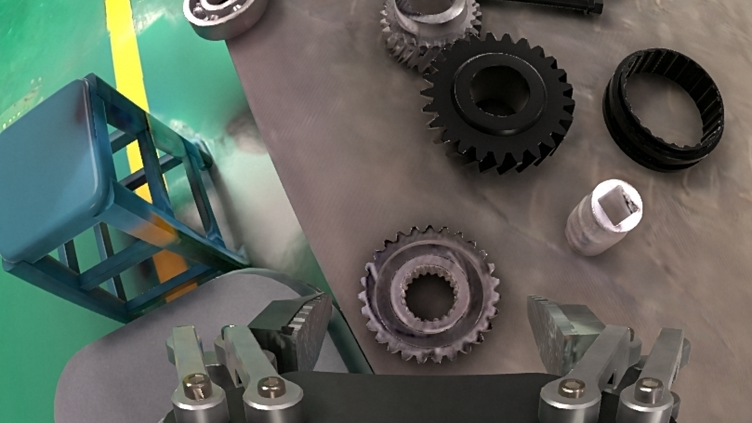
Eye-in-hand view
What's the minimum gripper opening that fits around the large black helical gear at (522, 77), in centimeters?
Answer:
6.3 centimeters
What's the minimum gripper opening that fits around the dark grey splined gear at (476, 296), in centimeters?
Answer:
5.4 centimeters
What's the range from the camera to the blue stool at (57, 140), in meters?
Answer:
0.538 meters
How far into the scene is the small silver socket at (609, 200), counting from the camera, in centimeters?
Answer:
19.8 centimeters
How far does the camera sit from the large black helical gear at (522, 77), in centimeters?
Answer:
21.0 centimeters
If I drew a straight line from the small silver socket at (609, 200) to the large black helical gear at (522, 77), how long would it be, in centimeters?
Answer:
6.7 centimeters
